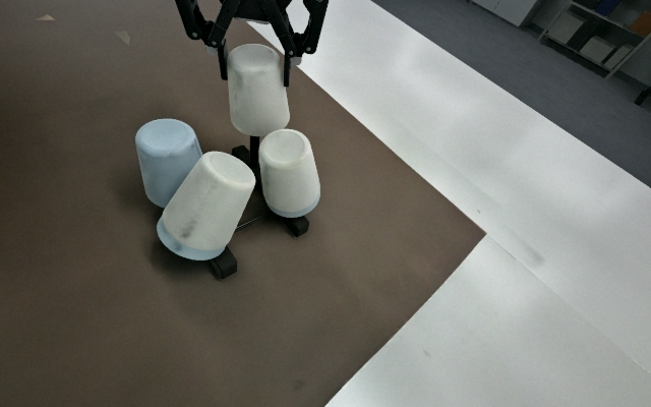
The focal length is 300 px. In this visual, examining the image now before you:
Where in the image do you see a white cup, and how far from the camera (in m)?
(264, 80), 0.326 m

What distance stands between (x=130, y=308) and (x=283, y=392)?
0.179m

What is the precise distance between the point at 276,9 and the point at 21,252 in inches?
14.25

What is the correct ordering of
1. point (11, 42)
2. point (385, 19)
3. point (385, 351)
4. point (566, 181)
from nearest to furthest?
point (385, 351) → point (11, 42) → point (566, 181) → point (385, 19)

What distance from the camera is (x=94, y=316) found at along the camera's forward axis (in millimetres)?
302

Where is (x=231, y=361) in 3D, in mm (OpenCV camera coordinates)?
(-95, 160, 308)

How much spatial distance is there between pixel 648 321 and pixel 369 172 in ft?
1.684

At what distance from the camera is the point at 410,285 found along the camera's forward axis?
417mm

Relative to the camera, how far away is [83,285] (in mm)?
317

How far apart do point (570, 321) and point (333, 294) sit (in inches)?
14.34

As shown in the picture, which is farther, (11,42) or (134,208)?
(11,42)

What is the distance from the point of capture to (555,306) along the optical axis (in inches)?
18.08

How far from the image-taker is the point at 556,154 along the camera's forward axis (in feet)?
2.516

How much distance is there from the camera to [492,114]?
2.664 ft

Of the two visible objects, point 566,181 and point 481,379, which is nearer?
point 481,379

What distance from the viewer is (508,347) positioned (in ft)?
1.304

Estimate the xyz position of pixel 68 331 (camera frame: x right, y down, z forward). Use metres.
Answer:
(-0.245, 0.122, 0.290)

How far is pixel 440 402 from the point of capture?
0.335m
